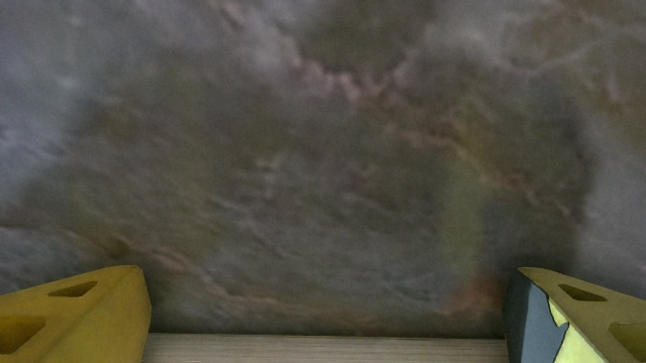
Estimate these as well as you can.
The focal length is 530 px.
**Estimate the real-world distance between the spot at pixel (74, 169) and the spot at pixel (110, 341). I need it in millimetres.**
Approximately 29 mm.

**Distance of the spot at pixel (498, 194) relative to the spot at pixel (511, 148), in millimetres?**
That's roughly 9 mm.

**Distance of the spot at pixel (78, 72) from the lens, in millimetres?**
I'd estimate 79 mm.

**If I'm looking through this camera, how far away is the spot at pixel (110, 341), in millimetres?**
Looks like 83 mm.

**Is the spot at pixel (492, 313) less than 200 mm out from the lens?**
Yep.

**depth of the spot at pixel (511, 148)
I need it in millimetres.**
Roughly 85 mm from the viewpoint.

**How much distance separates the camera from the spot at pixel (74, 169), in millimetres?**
Somewhere near 88 mm.

